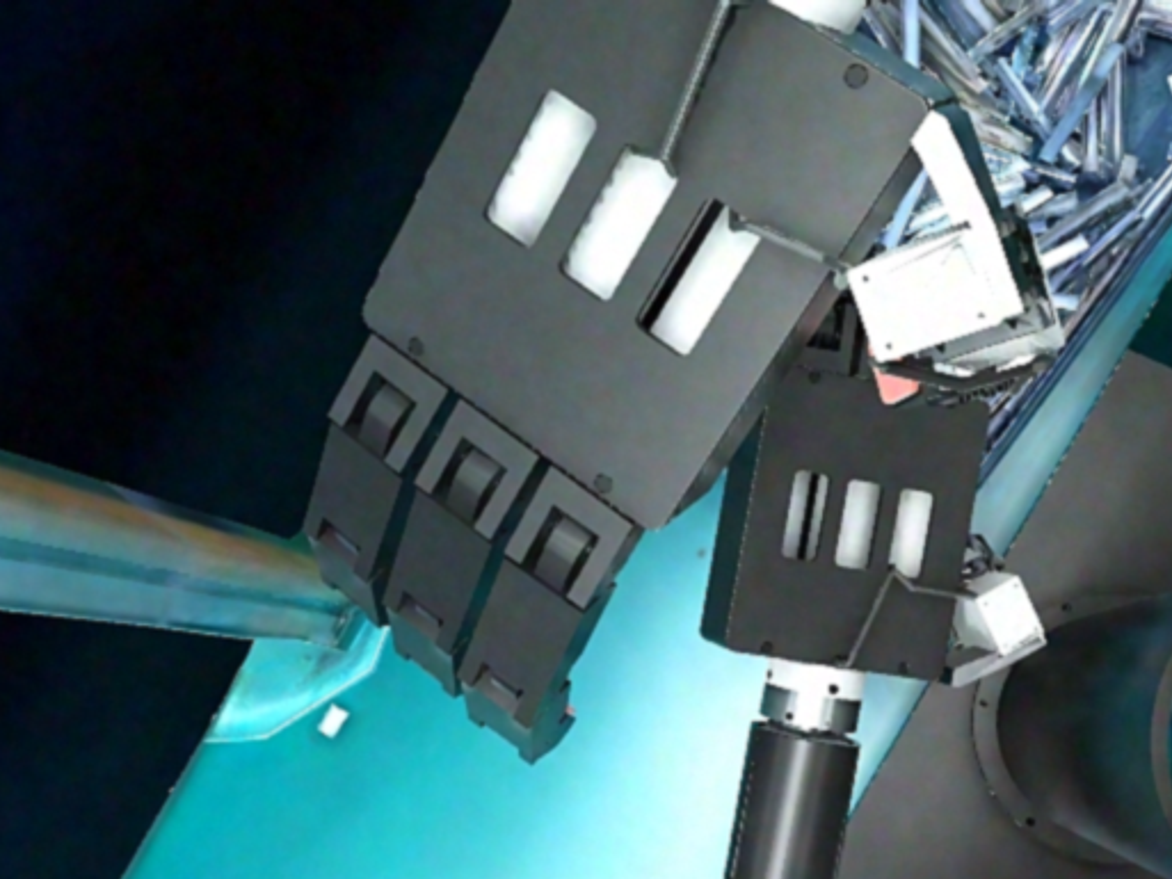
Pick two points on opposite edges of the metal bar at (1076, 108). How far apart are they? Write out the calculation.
Actual size ≈ 7.9 cm
Edge pixels: (1044, 161), (1118, 43)
Size in pixels = √((1118 − 1044)² + (161 − 43)²) = 139 px
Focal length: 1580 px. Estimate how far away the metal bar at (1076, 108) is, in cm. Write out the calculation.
Distance = focal length × actual size ÷ size in pixels = 1580 × 7.9 ÷ 139 = 89.8 cm
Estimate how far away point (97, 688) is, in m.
1.045
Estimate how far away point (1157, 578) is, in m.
1.199
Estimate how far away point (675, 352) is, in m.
0.411
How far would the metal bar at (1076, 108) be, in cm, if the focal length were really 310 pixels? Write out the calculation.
Distance = focal length × actual size ÷ size in pixels = 310 × 7.9 ÷ 139 = 17.6 cm
